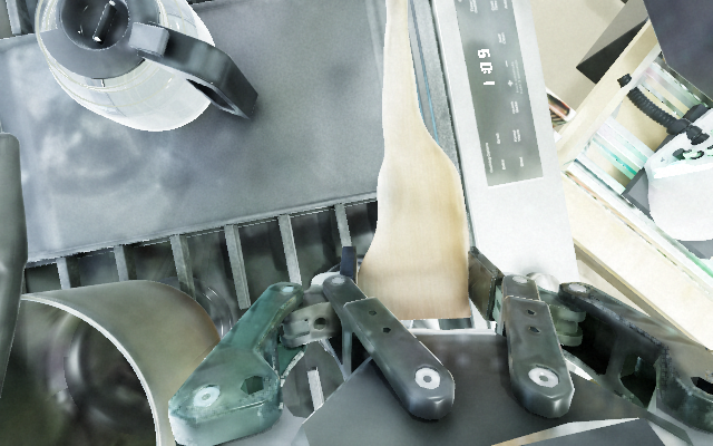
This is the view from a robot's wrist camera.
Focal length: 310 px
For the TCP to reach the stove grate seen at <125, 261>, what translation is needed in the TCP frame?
left 10.5 inches, down 2.5 inches and forward 5.6 inches
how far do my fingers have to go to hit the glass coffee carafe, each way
left 7.3 inches, up 5.0 inches and forward 4.0 inches
